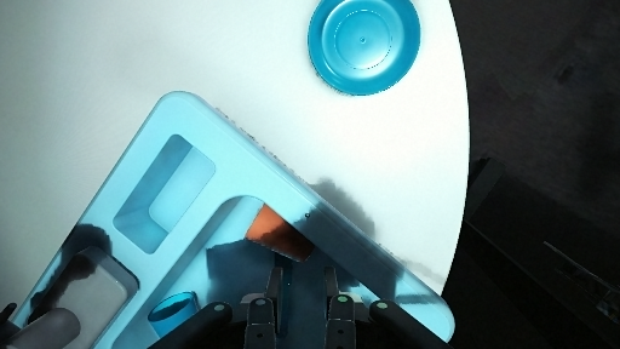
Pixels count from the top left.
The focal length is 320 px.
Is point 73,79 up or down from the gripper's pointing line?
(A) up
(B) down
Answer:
A
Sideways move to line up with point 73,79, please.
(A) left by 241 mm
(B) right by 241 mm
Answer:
A
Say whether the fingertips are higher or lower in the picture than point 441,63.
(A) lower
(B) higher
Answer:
A
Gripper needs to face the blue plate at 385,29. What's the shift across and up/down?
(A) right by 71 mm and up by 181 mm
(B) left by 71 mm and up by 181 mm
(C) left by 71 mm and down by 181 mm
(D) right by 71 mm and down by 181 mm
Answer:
A
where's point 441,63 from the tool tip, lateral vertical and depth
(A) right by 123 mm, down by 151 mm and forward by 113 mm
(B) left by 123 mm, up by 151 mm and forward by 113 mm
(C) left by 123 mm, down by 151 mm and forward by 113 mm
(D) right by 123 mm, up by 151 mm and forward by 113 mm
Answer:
D
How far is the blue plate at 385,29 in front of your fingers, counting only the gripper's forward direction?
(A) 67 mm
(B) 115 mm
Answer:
B
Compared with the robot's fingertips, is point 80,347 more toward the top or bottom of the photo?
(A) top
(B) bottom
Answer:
B
